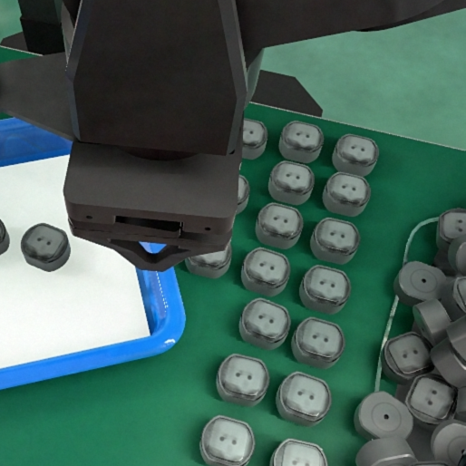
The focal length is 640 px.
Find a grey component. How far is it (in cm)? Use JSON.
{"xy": [263, 276], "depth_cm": 37.4}
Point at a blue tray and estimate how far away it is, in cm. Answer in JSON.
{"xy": [163, 300], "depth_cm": 35.7}
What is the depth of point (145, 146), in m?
0.224
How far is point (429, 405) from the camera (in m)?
0.334
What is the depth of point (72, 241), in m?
0.396
